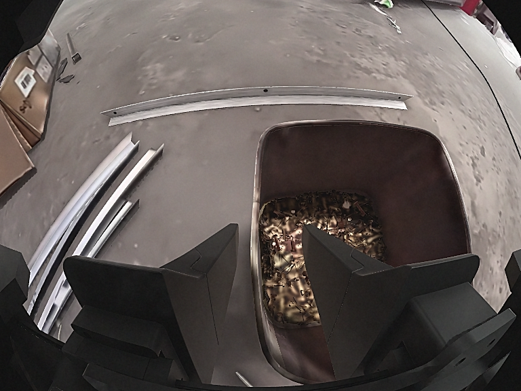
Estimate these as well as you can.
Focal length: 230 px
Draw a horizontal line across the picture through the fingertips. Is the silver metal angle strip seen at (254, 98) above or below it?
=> Above.
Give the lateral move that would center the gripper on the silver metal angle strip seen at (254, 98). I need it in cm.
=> Left: 1.2 centimetres.
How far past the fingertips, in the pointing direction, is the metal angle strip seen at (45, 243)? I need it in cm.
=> Roughly 9.0 centimetres.
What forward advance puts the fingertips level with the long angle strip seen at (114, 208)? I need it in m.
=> Roughly 0.119 metres.
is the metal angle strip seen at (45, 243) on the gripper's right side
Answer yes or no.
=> No.
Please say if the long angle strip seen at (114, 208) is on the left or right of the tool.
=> Left.
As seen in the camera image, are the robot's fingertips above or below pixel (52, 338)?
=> Above.
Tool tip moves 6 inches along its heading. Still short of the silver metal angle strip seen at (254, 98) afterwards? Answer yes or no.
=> Yes.
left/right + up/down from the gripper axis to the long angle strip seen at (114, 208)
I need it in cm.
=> Left: 18.1 centimetres, down: 3.8 centimetres.
